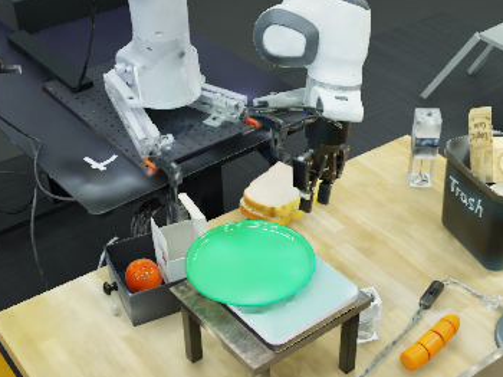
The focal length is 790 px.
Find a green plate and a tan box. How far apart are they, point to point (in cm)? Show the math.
Green plate: at (236, 268), depth ≈ 107.0 cm
Tan box: at (487, 166), depth ≈ 133.1 cm
Difference in the image plane ≈ 43.7 cm
Depth difference = 133.1 - 107.0 = 26.1 cm
Distance = √(difference in the image plane² + depth difference²) = √(43.7² + 26.1²) = 50.9 cm
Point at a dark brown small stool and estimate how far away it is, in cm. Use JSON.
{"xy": [217, 324], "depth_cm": 103.9}
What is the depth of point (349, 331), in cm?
110.5
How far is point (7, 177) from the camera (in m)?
2.780
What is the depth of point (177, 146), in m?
1.606
